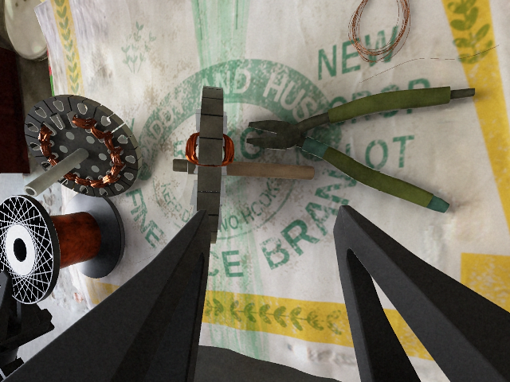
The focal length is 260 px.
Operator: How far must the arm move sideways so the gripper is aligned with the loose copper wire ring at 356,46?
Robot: 0.077 meters right
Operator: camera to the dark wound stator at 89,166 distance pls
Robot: roughly 0.307 meters
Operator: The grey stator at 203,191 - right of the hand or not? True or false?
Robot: false
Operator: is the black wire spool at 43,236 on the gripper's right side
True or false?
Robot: false
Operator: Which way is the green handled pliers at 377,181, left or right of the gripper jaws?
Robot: right
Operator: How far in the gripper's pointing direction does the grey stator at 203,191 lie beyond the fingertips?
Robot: roughly 0.055 meters
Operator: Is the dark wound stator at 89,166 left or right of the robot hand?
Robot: left
